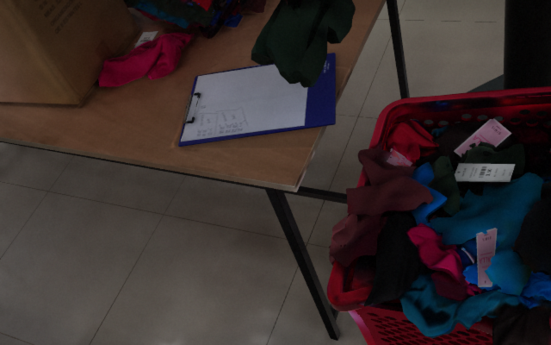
<question>How far is the red shopping cart at 445,111 from me, looking through this camera? Reply in plain English.</question>
<answer>It's 1.10 meters away.</answer>
<question>Where along the depth axis is the dark green garment at 299,55, counting from the camera? Reply in plain English.</question>
<answer>Estimated at 1.09 meters.</answer>
<question>Between point 157,31 and the maroon garment at 411,196, which is nearer the lens? Reply in plain English.</question>
<answer>The maroon garment at 411,196 sits closer.</answer>
